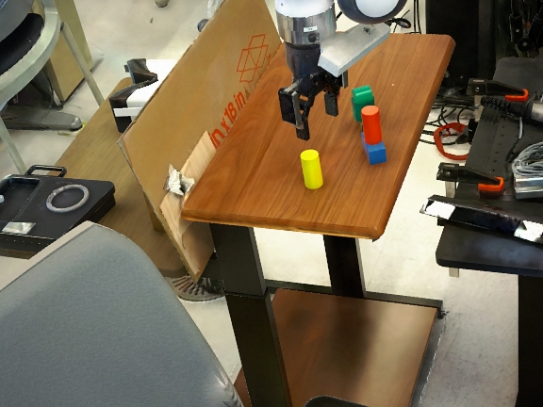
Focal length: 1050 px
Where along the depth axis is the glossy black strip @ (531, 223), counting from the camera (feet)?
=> 5.3
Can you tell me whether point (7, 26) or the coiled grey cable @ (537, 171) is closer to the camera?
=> coiled grey cable @ (537, 171)
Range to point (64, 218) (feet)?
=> 6.4
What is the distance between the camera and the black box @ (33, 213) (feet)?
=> 6.5
